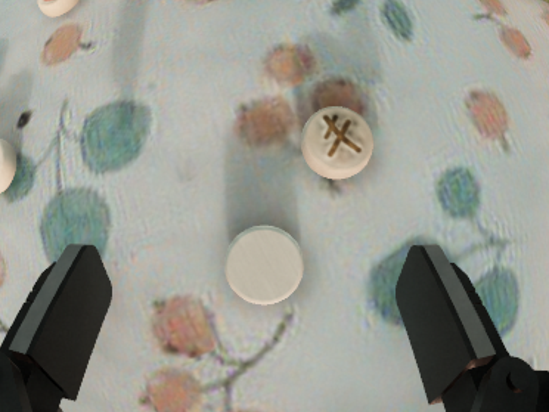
How far back from the lens is the point at (197, 279)? Measure in cm.

10.4 cm.

Please compare the point at (99, 299) and the point at (545, 200) and say which is nearer to the camera.

The point at (99, 299).

How far off is the point at (58, 142) from whoever took this picture? Measure in cm.

11.0 cm.

